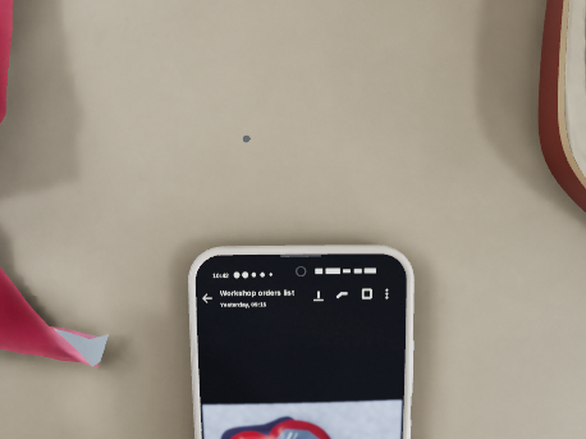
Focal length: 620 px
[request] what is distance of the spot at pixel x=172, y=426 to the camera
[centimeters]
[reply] ~22.5 cm
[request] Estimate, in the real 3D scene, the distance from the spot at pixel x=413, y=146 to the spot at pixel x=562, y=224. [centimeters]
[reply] ~6.5 cm
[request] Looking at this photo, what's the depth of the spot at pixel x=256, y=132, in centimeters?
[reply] ~22.4 cm
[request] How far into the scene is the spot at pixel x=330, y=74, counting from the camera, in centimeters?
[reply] ~22.4 cm
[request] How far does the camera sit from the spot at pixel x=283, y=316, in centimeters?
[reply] ~21.3 cm
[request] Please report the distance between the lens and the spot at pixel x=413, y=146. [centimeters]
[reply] ~22.3 cm
